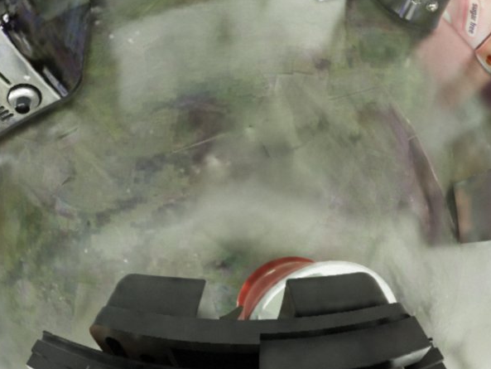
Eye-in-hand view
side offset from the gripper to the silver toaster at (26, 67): left by 25 centimetres
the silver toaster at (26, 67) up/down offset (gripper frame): up by 18 centimetres
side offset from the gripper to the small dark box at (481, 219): right by 28 centimetres
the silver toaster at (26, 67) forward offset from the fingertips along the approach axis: 10 centimetres
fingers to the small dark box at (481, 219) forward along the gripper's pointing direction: 7 centimetres
